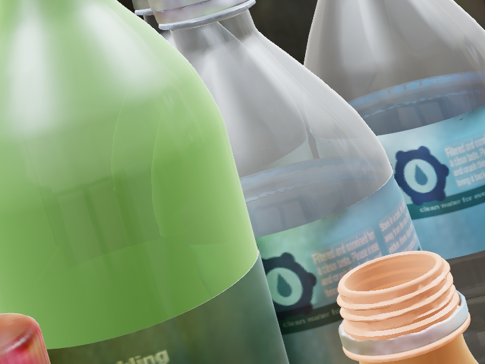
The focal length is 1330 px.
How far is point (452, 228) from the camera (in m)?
0.430
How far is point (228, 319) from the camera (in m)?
0.318
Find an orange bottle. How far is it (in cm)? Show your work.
Location: (414, 309)
Edge pixels: (341, 307), (467, 307)
Span in pixels = 467 - 341 = 126 px
Actual span: about 3.0 cm
Distance = focal length * actual span / span in pixels = 1330 * 3.0 / 126 = 31.7 cm
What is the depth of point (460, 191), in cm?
42.7
